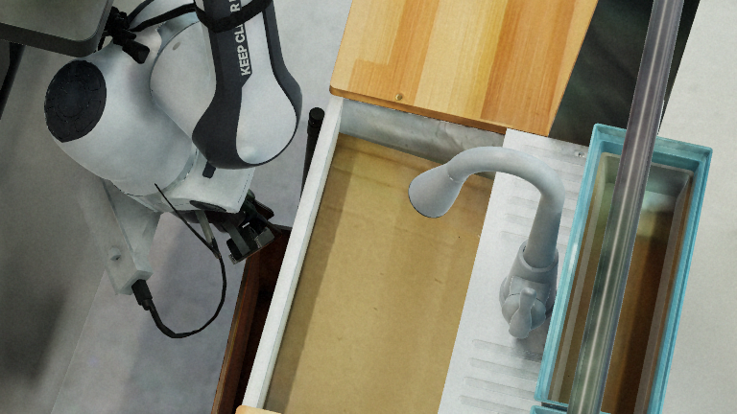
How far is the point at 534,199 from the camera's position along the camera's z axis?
2502mm

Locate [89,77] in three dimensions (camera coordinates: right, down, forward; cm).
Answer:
(-23.6, -11.0, 243.8)

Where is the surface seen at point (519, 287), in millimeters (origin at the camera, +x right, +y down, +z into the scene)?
(125, 67, 2391)

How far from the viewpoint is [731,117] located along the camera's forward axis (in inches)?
127.93

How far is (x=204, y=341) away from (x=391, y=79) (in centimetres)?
59.1

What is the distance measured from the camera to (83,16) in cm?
240.1

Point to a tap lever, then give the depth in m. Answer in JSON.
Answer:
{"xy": [531, 309], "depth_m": 2.378}

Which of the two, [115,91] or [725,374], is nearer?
[115,91]

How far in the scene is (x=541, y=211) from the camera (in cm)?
231.3

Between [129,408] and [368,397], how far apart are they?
1.870 ft

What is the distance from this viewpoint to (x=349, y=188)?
259.0 centimetres

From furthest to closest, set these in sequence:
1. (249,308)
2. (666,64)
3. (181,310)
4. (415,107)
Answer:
(181,310) → (249,308) → (415,107) → (666,64)

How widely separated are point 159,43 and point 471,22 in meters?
0.304

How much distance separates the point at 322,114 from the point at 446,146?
166 mm

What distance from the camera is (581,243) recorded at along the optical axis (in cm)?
232.0

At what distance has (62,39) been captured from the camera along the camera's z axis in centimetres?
239.0

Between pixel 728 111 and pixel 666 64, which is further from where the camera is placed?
pixel 728 111

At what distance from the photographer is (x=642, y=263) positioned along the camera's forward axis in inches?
92.73
